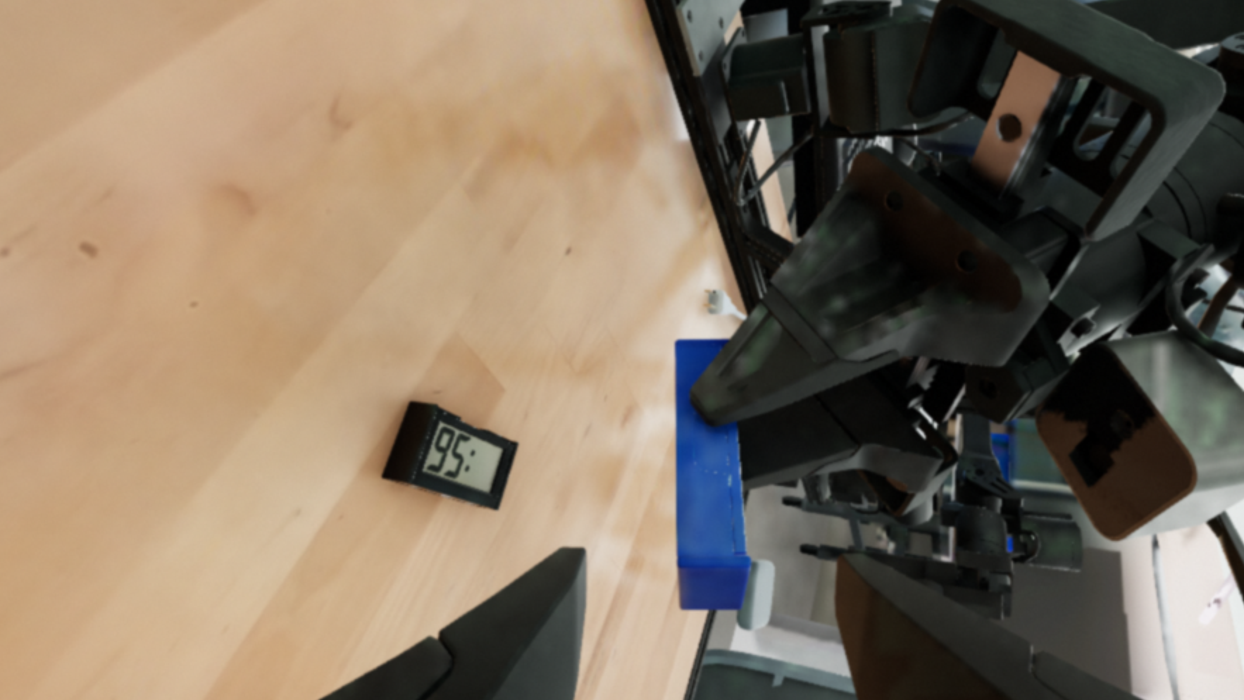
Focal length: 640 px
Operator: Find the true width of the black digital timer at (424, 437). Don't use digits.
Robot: Three centimetres.
